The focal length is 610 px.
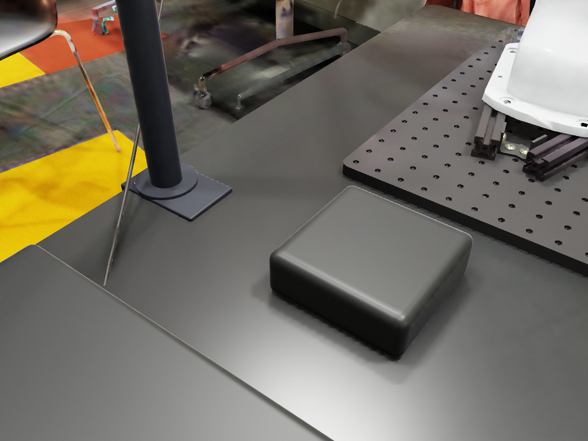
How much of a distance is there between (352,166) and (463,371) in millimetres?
245

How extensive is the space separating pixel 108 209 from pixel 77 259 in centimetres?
7.0

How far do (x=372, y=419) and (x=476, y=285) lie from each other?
0.158 metres

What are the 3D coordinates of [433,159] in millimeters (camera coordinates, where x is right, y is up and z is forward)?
(141, 61, 616)

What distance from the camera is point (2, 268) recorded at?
381 millimetres

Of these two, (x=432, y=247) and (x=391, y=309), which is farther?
(x=432, y=247)

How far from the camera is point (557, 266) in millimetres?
515

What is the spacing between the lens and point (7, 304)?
1.171 ft

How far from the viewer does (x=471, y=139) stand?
0.647m

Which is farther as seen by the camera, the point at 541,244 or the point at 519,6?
the point at 519,6

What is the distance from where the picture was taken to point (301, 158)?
0.639 meters

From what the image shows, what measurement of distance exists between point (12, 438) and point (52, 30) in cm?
166.9

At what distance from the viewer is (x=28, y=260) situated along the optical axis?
38.6cm

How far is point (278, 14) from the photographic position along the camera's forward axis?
96.05 inches

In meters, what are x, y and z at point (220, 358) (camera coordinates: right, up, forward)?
(-0.053, -0.099, 0.437)

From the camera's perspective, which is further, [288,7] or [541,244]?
[288,7]

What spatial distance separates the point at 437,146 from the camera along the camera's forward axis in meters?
0.638
